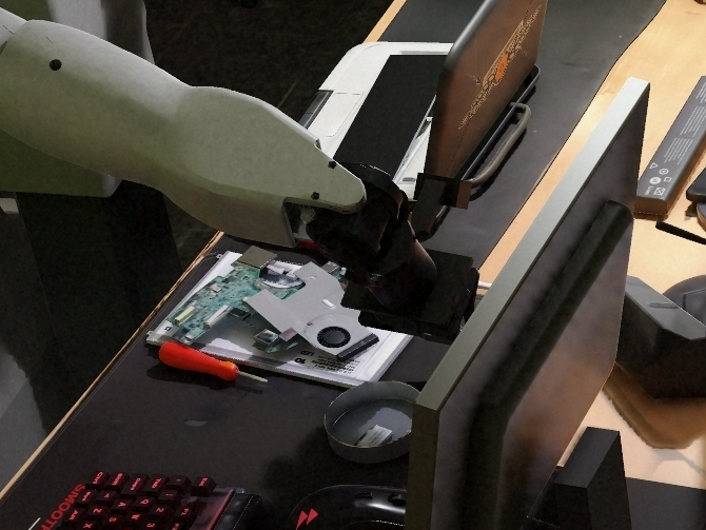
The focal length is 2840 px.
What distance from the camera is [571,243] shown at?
7.034 feet

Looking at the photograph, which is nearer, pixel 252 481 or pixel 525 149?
pixel 252 481

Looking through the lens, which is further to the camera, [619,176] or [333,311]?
[333,311]

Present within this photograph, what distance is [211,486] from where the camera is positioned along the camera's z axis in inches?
93.04

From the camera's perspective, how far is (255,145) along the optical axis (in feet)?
7.497

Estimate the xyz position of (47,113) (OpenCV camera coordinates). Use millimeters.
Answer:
(-249, -124, 2324)

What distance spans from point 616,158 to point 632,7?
2.459 feet

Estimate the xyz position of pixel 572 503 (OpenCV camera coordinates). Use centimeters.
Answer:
(16.2, 17.6, 209.8)

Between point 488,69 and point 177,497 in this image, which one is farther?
point 488,69

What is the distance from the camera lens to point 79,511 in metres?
2.369

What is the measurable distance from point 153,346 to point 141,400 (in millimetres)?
82

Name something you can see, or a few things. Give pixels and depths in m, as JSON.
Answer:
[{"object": "laptop shell", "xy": [468, 96], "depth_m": 2.621}, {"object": "black monitor", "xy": [495, 392], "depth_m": 2.031}, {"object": "green laptop motherboard", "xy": [337, 327], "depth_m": 2.552}]

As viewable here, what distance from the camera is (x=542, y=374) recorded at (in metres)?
2.079

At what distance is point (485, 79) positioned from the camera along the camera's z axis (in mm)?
2656

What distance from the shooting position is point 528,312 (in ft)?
6.819

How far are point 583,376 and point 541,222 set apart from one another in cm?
17.5

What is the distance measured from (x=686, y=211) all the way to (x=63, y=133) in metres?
0.633

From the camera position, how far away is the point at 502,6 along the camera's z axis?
2620 millimetres
